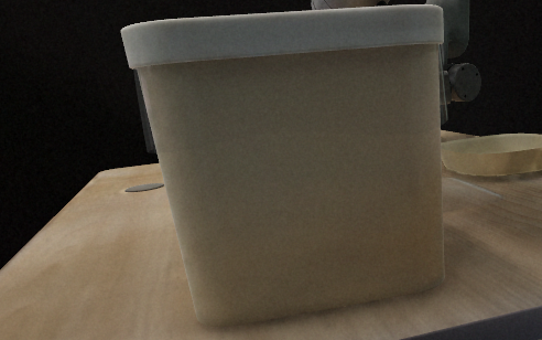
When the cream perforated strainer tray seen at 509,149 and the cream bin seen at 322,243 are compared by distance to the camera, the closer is the cream bin.
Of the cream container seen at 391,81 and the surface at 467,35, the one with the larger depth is the surface at 467,35.
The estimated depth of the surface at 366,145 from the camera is 279 millimetres.
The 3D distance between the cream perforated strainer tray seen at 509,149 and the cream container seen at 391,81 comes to 455 millimetres.
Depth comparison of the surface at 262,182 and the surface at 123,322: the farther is the surface at 123,322.
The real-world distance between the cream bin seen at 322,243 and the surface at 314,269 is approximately 15 millimetres.
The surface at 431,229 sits 292 millimetres from the camera.
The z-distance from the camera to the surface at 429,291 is 295 millimetres.
